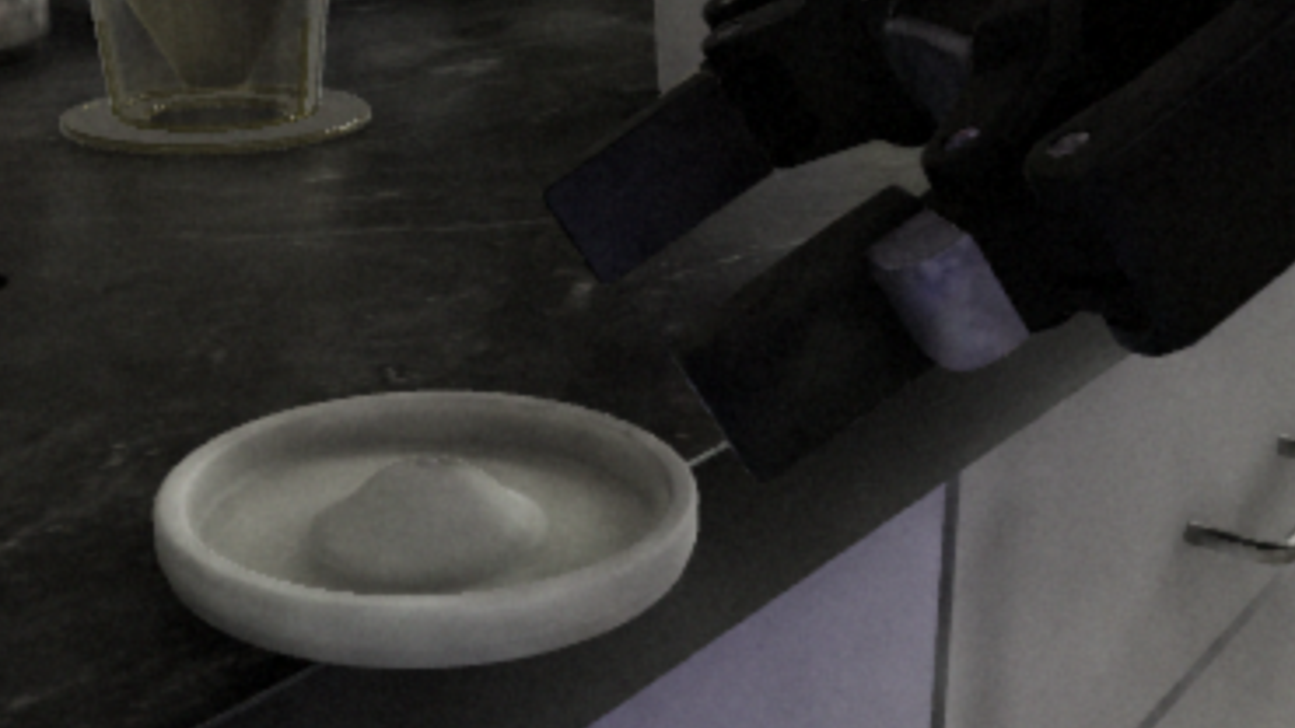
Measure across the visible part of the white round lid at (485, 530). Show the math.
Physical size ~ 7.9 cm
Endpoints: (154, 530), (696, 530)
Size in pixels = 696 - 154 = 542 px
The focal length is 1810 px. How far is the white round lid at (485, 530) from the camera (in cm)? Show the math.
Depth = focal length * physical size / size in pixels = 1810 * 7.9 / 542 = 26.4 cm
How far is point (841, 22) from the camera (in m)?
0.303
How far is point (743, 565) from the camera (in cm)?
33.5
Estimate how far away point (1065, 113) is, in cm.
23.9
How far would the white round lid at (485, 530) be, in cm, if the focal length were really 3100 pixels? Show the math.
Depth = focal length * physical size / size in pixels = 3100 * 7.9 / 542 = 45.2 cm
